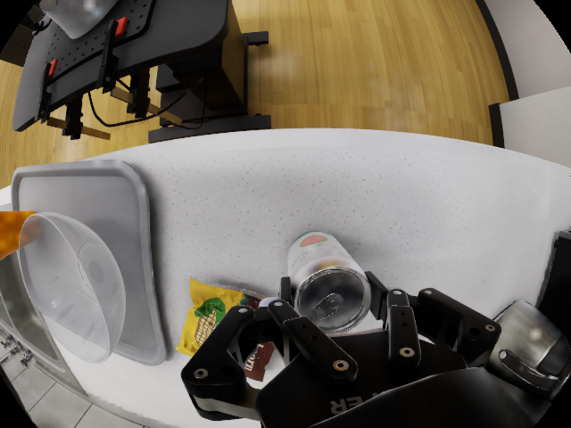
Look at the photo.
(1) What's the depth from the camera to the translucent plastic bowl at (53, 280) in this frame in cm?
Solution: Approximately 20.5 cm.
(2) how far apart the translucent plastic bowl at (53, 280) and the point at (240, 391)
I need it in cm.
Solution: Approximately 37.2 cm.
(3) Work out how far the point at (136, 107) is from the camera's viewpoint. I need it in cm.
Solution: Approximately 29.4 cm.
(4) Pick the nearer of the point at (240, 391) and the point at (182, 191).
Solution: The point at (240, 391).
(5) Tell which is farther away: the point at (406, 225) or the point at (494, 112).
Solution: The point at (494, 112).
